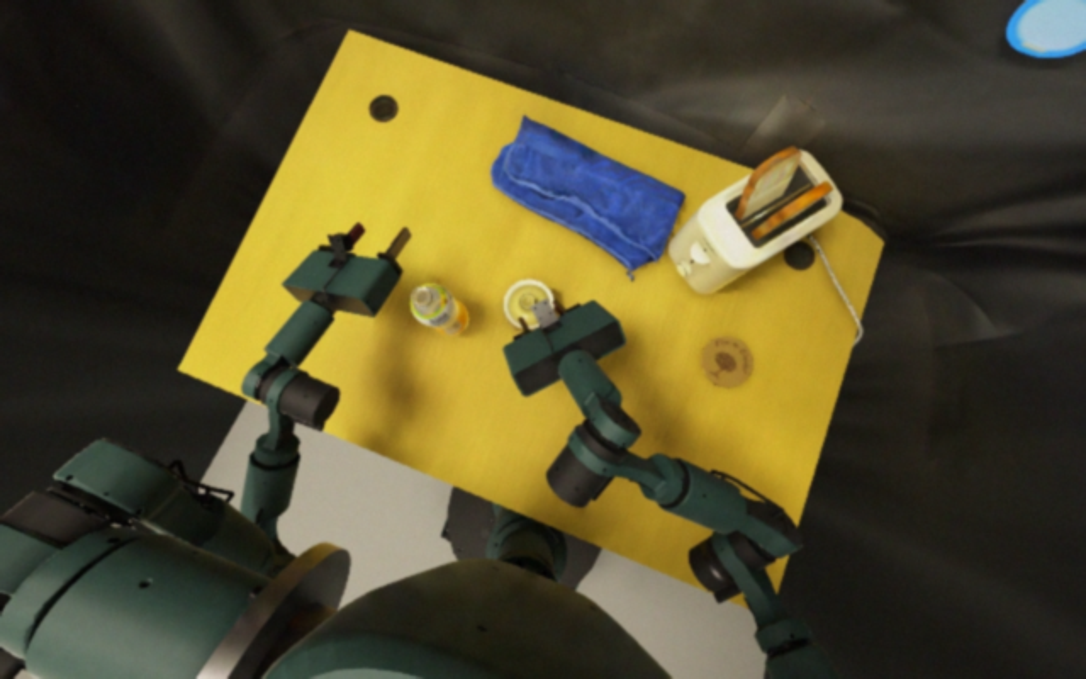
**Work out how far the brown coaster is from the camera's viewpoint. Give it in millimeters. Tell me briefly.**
Roughly 750 mm.

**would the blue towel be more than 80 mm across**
yes

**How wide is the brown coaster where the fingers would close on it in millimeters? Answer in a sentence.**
I'd estimate 96 mm.

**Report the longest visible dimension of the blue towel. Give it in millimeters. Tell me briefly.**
About 349 mm, I think.

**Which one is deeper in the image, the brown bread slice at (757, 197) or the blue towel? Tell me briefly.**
Looks like the blue towel.

